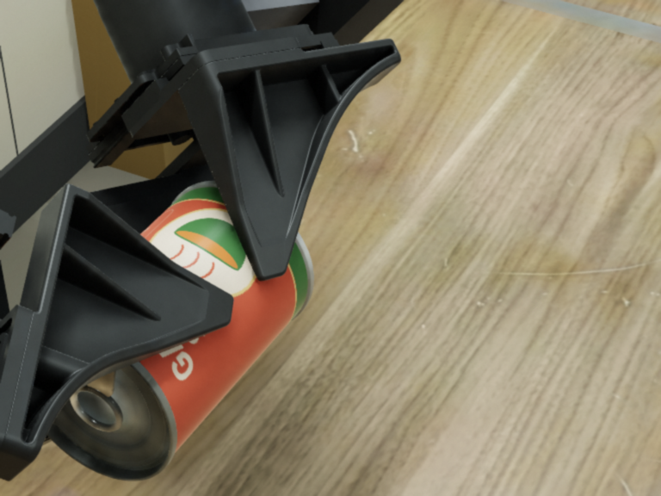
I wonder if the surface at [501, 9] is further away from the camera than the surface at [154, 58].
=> Yes.
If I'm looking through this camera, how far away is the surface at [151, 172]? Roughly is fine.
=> 234 centimeters.
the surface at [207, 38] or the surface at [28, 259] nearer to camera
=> The surface at [207, 38].
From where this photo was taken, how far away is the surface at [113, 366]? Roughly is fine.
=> 54 centimeters.
